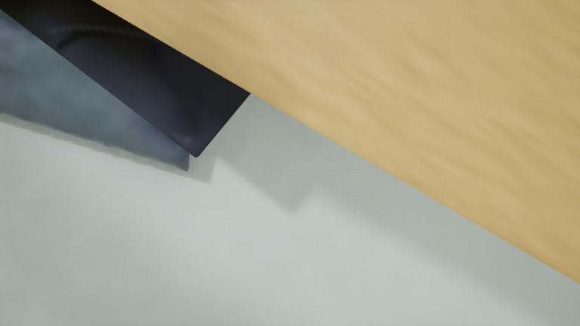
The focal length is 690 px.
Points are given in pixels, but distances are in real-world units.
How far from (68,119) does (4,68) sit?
56 mm

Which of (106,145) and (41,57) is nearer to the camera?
(41,57)

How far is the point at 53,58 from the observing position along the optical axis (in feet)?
1.589

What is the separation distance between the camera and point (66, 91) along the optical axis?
1.609 feet

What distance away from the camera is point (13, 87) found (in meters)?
0.493

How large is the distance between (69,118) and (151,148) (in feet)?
0.205

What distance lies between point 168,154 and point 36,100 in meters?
0.101

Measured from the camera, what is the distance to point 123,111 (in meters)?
0.494

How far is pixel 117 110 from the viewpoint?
495 millimetres

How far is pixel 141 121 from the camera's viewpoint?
0.500 m

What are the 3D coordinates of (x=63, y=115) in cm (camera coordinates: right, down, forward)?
(-16.4, -3.5, 50.1)

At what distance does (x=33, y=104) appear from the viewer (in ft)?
1.634

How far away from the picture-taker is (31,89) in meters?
0.492

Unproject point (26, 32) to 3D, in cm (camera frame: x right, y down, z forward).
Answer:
(-18.5, -9.1, 48.5)

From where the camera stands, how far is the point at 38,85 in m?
0.491

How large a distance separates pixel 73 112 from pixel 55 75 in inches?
1.14

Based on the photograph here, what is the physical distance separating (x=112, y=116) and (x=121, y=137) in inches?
0.70

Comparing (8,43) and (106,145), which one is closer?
(8,43)

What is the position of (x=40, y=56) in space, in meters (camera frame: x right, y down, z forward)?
(-0.175, -0.075, 0.485)
